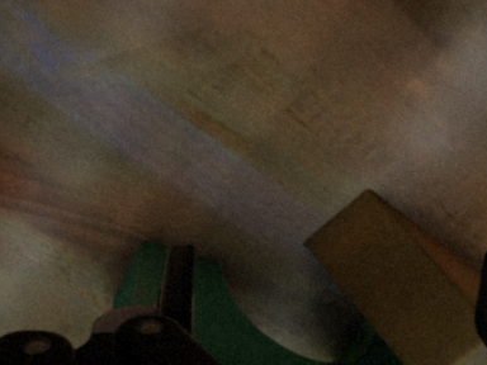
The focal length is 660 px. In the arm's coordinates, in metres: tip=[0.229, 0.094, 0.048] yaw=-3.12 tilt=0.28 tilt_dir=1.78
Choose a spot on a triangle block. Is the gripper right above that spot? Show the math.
Triangle block: at (417, 320)
Where the gripper would land: (285, 99)
Offset right in the picture ≈ 0.053 m
Offset up in the picture ≈ -0.077 m
Picture right, in the arm's axes = (cos(yaw), sin(yaw)) = (cos(-3.12), sin(-3.12)) = (-1.000, -0.022)
Picture up, in the arm's axes = (-sin(yaw), cos(yaw)) = (0.022, -1.000)
Move = offset right × picture right + offset up × picture up = 0.053 × (-1.000, -0.022) + (-0.077) × (0.022, -1.000) = (-0.055, 0.076) m
Target = tip + move = (0.229, 0.094) + (-0.055, 0.076) = (0.174, 0.170) m
Length of the move = √((-0.055)² + 0.076²) = 0.094 m
Lined up (within 0.02 m)? 0.094 ≥ 0.02, so no
